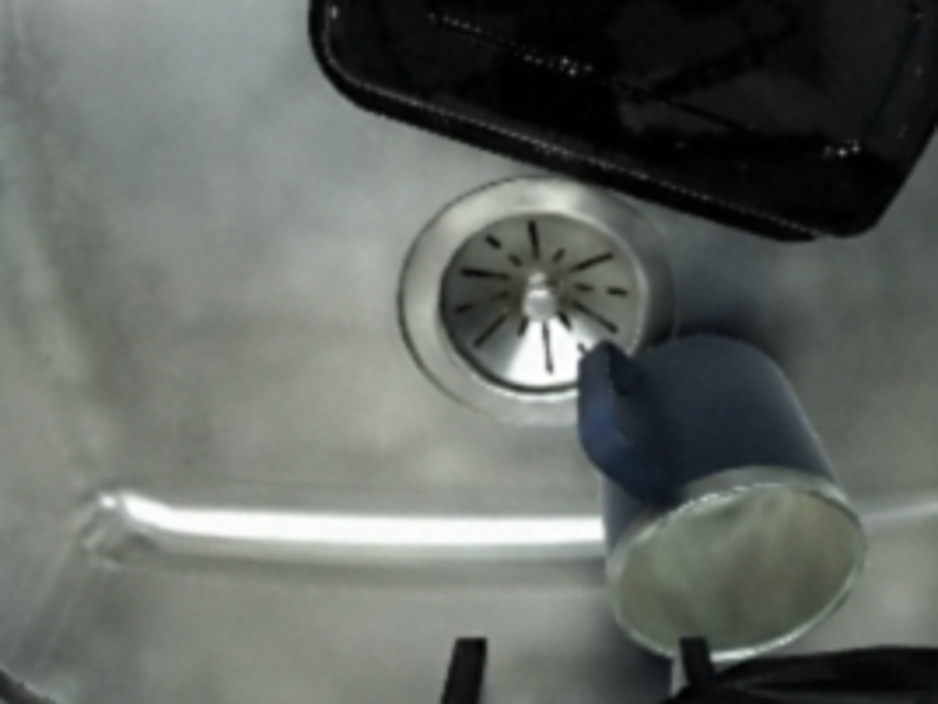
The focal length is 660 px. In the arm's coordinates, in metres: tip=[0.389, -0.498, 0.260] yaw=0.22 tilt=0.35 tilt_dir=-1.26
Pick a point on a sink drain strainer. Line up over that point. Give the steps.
Sink drain strainer: pixel (512, 309)
Going straight down, the gripper lands at: (561, 313)
Gap right in the picture ≈ -0.022 m
Gap up in the picture ≈ 0.003 m
Picture right, in the arm's axes = (cos(yaw), sin(yaw)) = (cos(0.22), sin(0.22)) = (0.976, 0.218)
Picture up, in the arm's axes = (-sin(yaw), cos(yaw)) = (-0.218, 0.976)
Move = gap right × picture right + gap up × picture up = -0.022 × (0.976, 0.218) + 0.003 × (-0.218, 0.976) = (-0.022, -0.002) m
New position = tip + move = (0.389, -0.498) + (-0.022, -0.002) = (0.367, -0.500) m
Length of the move = √((-0.022)² + (-0.002)²) = 0.022 m
Already lined up (within 0.02 m)? 0.022 ≥ 0.02, so no
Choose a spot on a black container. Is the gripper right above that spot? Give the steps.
Black container: pixel (761, 43)
Going straight down, the gripper lands at: (561, 313)
Gap right in the picture ≈ 0.053 m
Gap up in the picture ≈ 0.127 m
Picture right, in the arm's axes = (cos(yaw), sin(yaw)) = (cos(0.22), sin(0.22)) = (0.976, 0.218)
Picture up, in the arm's axes = (-sin(yaw), cos(yaw)) = (-0.218, 0.976)
Move = gap right × picture right + gap up × picture up = 0.053 × (0.976, 0.218) + 0.127 × (-0.218, 0.976) = (0.024, 0.136) m
New position = tip + move = (0.389, -0.498) + (0.024, 0.136) = (0.413, -0.362) m
Length of the move = √(0.024² + 0.136²) = 0.138 m
Lined up (within 0.02 m)? 0.138 ≥ 0.02, so no
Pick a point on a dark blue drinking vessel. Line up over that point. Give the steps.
Dark blue drinking vessel: pixel (729, 520)
Going straight down, the gripper lands at: (561, 313)
Gap right in the picture ≈ 0.075 m
Gap up in the picture ≈ -0.074 m
Picture right, in the arm's axes = (cos(yaw), sin(yaw)) = (cos(0.22), sin(0.22)) = (0.976, 0.218)
Picture up, in the arm's axes = (-sin(yaw), cos(yaw)) = (-0.218, 0.976)
Move = gap right × picture right + gap up × picture up = 0.075 × (0.976, 0.218) + (-0.074) × (-0.218, 0.976) = (0.089, -0.056) m
New position = tip + move = (0.389, -0.498) + (0.089, -0.056) = (0.478, -0.554) m
Length of the move = √(0.089² + (-0.056)²) = 0.105 m
Already lined up (within 0.02 m)? 0.105 ≥ 0.02, so no
